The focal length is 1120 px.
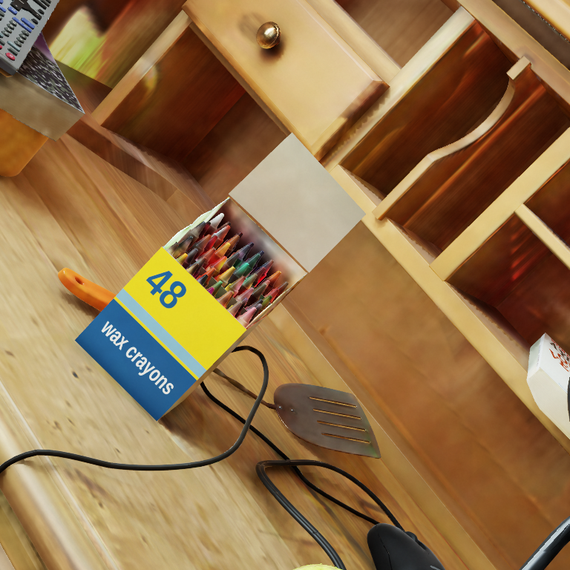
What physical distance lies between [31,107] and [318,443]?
0.326m

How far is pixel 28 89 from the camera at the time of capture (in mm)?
775

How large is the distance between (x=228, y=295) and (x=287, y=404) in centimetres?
21.4

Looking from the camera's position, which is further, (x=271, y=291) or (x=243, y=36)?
(x=243, y=36)

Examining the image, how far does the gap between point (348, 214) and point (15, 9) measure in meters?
0.299

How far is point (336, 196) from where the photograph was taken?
72.8cm

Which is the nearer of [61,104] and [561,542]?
[561,542]

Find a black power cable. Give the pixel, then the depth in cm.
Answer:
(270,485), 72.0 cm

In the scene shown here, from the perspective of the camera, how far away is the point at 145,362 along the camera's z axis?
2.272ft

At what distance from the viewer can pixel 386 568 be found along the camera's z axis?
30.02 inches

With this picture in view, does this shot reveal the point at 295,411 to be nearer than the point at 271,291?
No

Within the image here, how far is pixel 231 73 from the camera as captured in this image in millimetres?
985

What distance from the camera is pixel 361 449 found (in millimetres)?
872

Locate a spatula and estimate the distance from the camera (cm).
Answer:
(287, 401), 87.5 cm

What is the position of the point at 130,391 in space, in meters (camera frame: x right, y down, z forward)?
(-0.097, 0.067, 0.697)

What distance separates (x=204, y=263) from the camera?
698mm

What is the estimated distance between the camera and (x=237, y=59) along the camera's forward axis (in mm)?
963

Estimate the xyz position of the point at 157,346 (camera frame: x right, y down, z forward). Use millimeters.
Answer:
(-79, 38, 689)

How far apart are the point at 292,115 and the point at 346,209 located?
225mm
